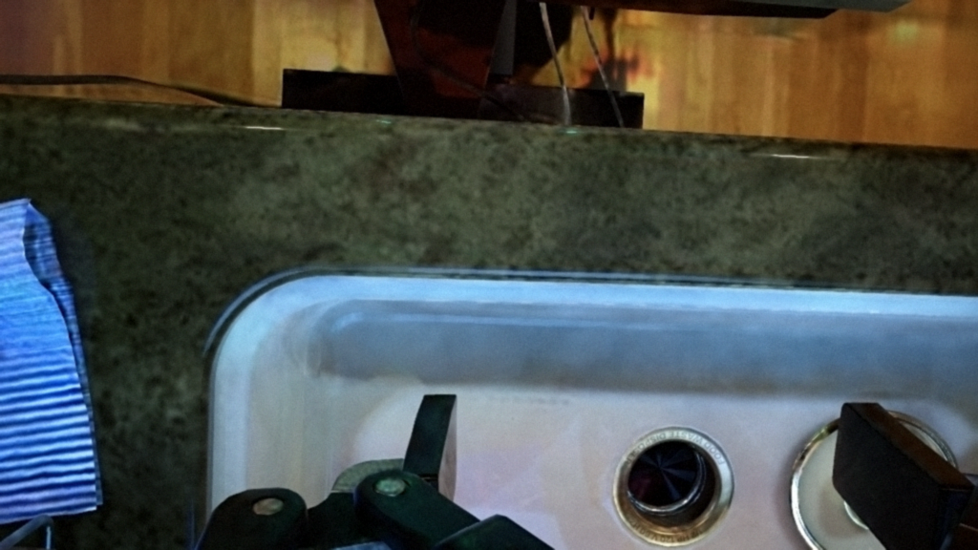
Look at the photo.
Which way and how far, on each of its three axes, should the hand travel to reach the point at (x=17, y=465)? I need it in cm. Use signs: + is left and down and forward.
[30.8, 12.3, 18.6]
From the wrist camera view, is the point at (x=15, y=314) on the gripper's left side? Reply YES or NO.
YES
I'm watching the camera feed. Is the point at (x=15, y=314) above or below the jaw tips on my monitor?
above
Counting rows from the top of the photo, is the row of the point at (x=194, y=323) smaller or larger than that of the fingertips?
smaller
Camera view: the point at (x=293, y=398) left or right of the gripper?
left
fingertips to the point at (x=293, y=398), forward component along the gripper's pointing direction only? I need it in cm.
35.2
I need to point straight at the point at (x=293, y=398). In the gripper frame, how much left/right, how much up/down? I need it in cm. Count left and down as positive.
[20.3, 15.6]
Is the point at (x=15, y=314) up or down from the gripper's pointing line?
down
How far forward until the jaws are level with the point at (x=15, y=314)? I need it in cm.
19.0
